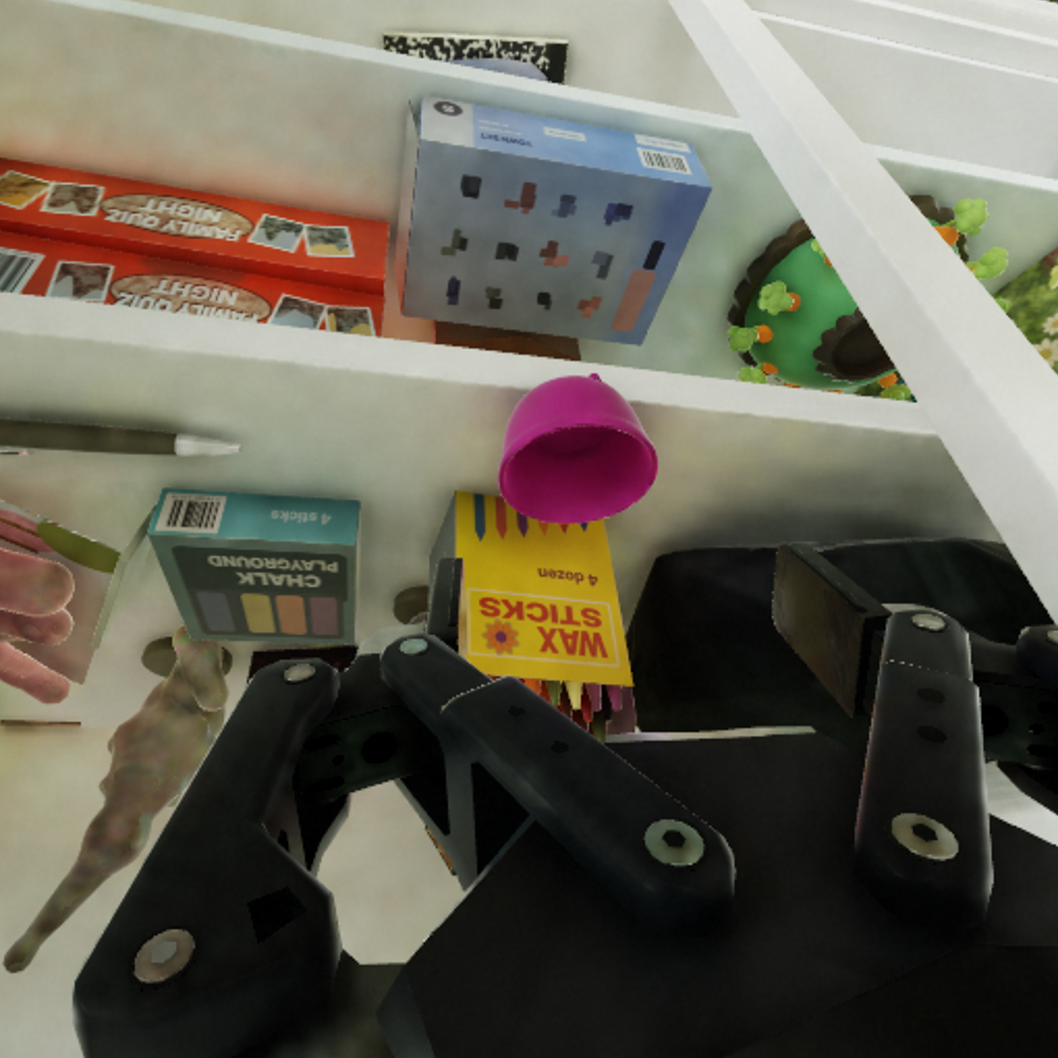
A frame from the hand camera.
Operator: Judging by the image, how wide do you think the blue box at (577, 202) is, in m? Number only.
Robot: 0.197
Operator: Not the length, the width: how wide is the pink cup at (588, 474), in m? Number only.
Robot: 0.056
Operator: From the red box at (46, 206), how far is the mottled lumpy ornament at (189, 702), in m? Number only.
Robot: 0.331
